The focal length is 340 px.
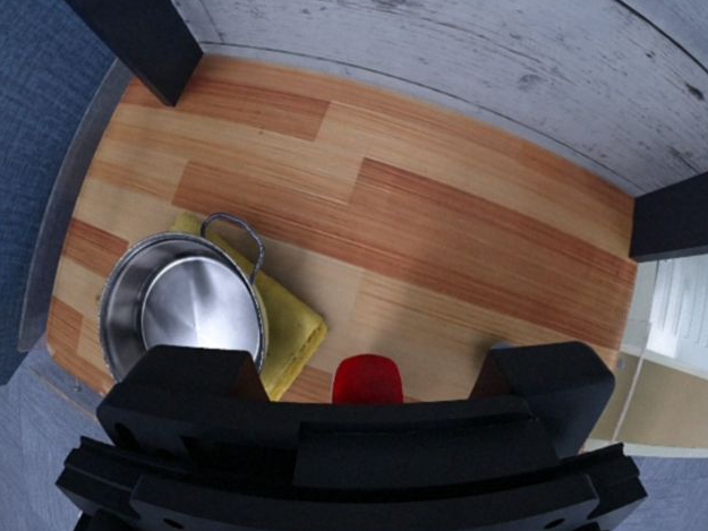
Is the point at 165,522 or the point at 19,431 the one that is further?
the point at 19,431

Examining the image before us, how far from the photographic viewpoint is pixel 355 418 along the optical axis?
1.41 inches

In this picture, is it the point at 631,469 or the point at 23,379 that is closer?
the point at 631,469

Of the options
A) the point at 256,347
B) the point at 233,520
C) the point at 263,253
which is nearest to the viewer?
the point at 233,520

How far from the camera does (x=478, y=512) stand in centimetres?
2.4

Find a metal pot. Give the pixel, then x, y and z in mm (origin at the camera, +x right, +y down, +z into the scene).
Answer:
[137, 309], at (-130, 26, 175)

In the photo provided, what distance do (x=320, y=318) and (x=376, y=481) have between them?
150mm

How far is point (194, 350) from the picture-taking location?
49 mm

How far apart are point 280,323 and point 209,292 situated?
4.4 cm

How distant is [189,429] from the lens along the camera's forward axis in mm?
35

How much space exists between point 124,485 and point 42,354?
46.51 inches

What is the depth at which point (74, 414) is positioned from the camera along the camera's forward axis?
2.288 ft

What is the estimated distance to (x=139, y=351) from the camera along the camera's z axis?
172 mm

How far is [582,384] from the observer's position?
0.039 m

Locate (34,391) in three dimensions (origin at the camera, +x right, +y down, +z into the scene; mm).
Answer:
(-1041, 408, 703)

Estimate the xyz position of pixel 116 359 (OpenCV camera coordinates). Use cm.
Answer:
(-13.1, 5.2, 15.1)

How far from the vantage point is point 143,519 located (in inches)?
1.02

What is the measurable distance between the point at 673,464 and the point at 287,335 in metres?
1.392
